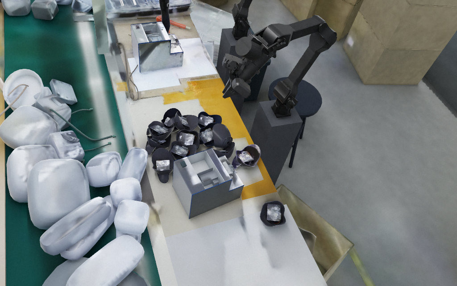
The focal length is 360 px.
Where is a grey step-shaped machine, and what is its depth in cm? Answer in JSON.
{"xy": [193, 187], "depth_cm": 104.2}
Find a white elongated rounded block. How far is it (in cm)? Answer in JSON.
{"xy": [121, 255], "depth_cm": 93.3}
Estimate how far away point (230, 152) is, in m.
1.25
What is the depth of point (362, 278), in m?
1.90
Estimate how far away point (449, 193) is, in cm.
234.3
